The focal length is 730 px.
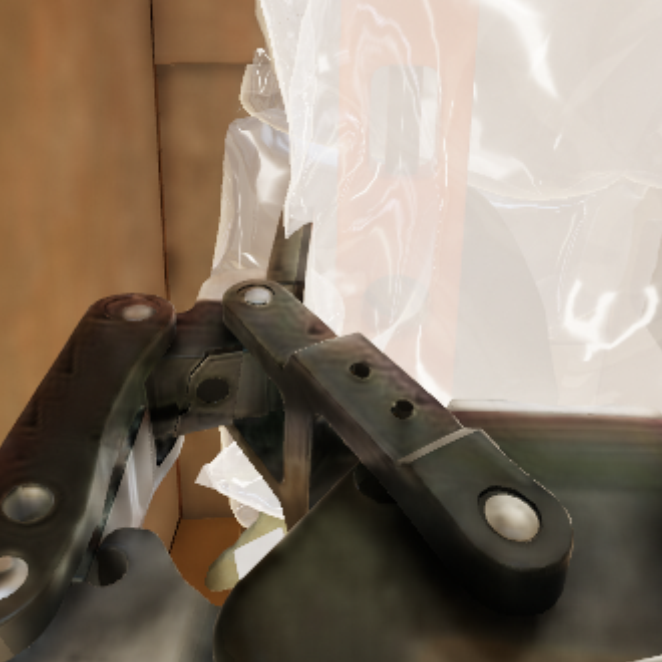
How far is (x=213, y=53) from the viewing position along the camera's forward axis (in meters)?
0.271

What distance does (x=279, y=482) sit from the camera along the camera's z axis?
11.7 centimetres

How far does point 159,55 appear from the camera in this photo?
27.1 centimetres

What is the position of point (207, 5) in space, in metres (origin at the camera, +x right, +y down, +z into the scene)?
(-0.049, -0.127, 0.263)

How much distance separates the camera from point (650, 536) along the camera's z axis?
8.6cm

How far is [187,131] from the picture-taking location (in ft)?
0.967

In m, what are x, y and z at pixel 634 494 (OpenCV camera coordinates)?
(0.036, 0.018, 0.091)

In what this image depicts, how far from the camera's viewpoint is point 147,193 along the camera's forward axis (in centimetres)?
28.4

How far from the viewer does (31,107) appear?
0.560 ft

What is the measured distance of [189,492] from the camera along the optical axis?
384 mm
